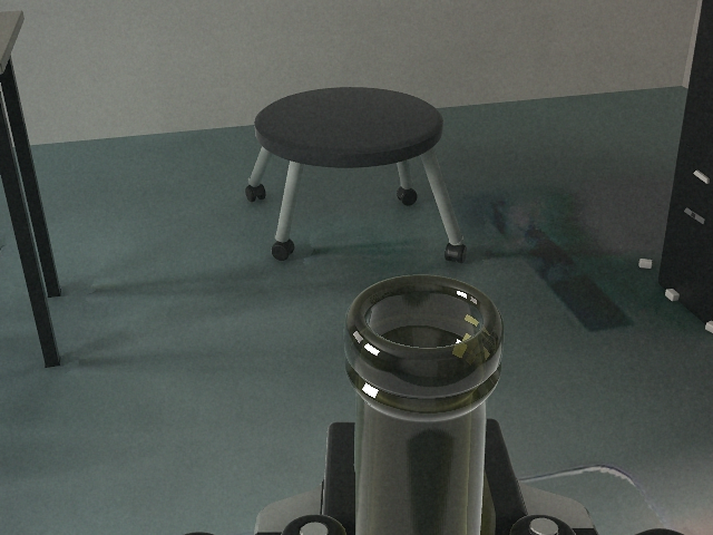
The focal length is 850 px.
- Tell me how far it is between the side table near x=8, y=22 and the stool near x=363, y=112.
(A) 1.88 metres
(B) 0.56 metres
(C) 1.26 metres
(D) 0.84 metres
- (D) 0.84 metres
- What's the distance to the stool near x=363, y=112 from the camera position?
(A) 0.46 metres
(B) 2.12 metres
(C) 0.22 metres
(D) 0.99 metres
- (B) 2.12 metres
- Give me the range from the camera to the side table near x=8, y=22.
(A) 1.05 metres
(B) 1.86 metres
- (B) 1.86 metres
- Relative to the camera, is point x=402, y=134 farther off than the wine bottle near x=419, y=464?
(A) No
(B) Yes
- (B) Yes
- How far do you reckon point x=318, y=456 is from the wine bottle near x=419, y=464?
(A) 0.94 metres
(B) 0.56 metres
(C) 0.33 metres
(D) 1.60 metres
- (D) 1.60 metres
